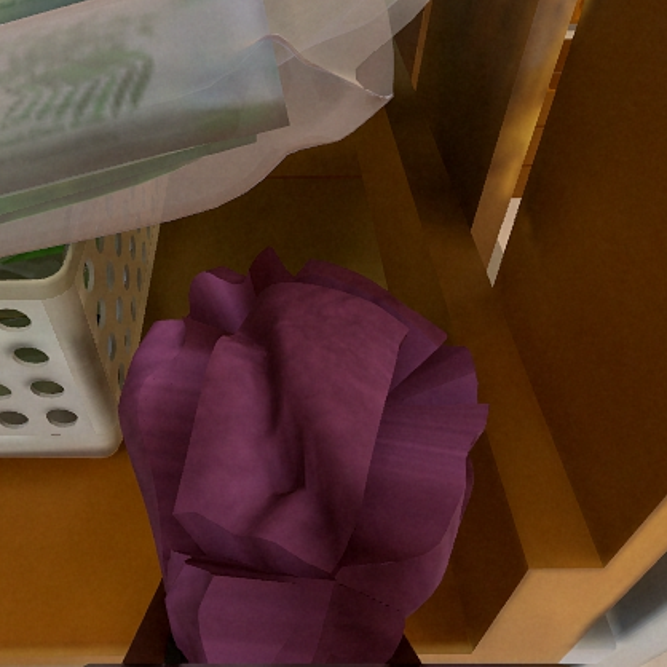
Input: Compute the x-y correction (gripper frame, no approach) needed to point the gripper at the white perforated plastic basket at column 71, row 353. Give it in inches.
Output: left by 2.2 inches / up by 2.4 inches
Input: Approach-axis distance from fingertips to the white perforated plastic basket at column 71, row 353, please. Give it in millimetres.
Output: roughly 24 millimetres
